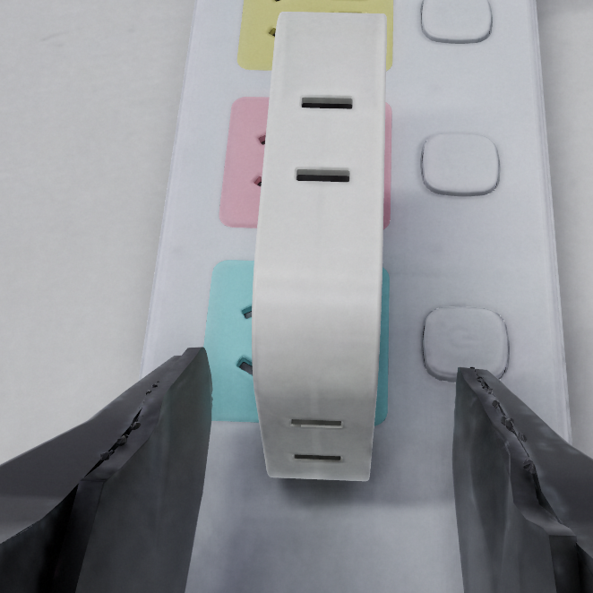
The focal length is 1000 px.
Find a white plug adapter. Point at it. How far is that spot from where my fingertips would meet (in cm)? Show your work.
Where the fingertips would meet: pixel (328, 357), depth ≈ 14.7 cm
White plug adapter: pixel (294, 373), depth ≈ 12.9 cm
Forward = object depth - fingertip depth = 12.9 - 14.7 = -1.8 cm
Right of the fingertips ≈ -0.5 cm
Down from the fingertips ≈ 0.2 cm
Distance = √(forward² + right² + down²) = √((-1.8)² + (-0.5)² + 0.2²) = 1.9 cm
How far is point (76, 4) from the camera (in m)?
0.272
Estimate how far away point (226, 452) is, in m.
0.175
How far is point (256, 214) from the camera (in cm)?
19.9
